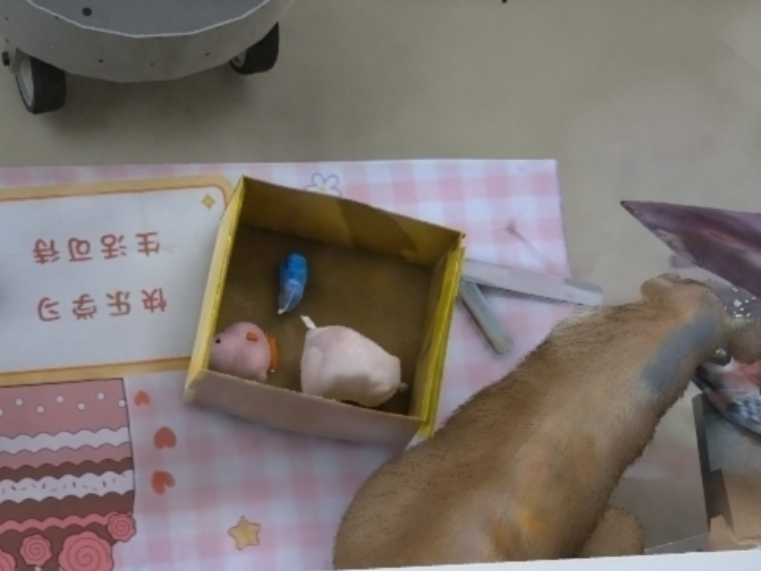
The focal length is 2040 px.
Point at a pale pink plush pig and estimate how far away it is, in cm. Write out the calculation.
Position in the image: (344, 363)
Edges: (302, 354), (400, 377)
Size in the image = sqrt((400 - 302)**2 + (377 - 354)**2) = 101 px
Real size ~ 10.2 cm
Depth = focal length * real size / size in the image = 2040 * 10.2 / 101 = 206.0 cm
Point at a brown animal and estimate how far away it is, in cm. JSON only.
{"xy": [507, 443], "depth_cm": 201.3}
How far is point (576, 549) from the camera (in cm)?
206.0
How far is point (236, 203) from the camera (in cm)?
201.9
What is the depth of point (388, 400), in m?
2.113
